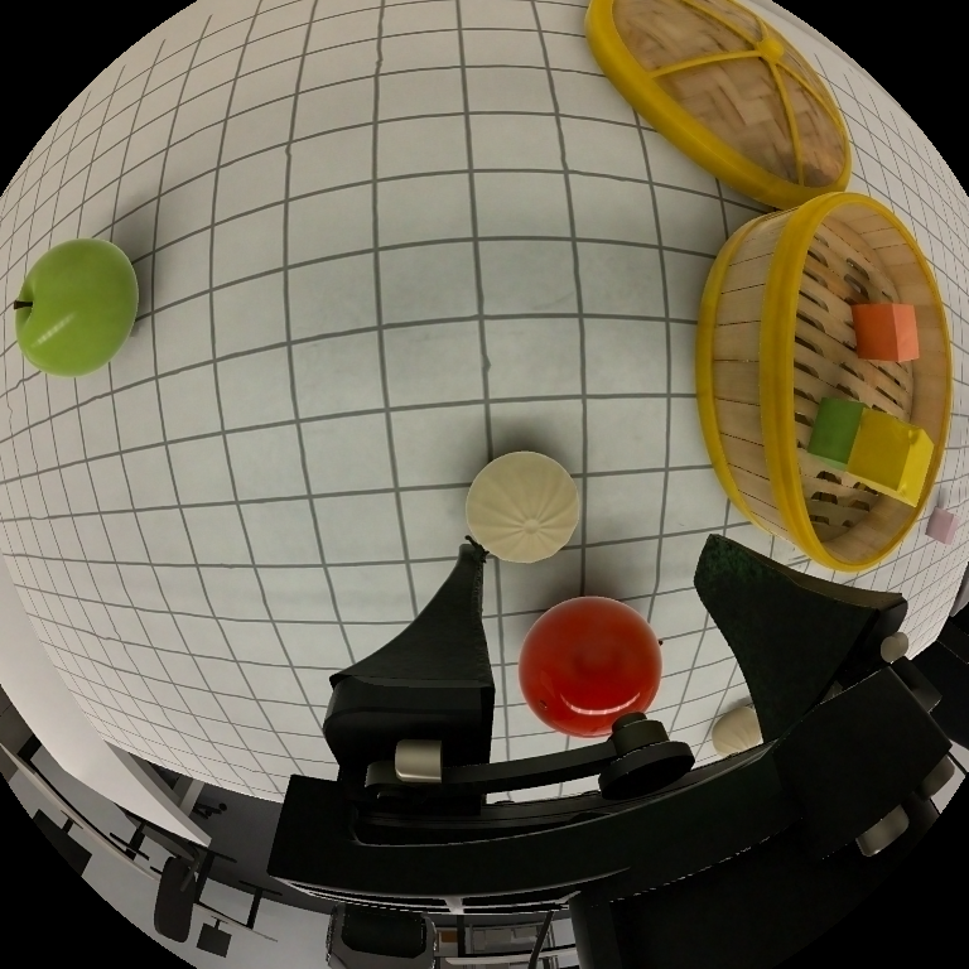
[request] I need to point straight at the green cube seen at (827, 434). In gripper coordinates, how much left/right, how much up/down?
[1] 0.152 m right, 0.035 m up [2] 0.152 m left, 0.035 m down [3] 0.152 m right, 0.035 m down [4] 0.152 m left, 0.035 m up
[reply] [1]
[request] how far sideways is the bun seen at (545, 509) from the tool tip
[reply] 0.010 m left
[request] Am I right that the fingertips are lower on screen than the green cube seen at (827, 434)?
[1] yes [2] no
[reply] [1]
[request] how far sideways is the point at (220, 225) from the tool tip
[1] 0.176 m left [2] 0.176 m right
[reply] [1]
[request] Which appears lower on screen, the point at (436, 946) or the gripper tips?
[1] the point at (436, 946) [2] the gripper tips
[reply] [1]
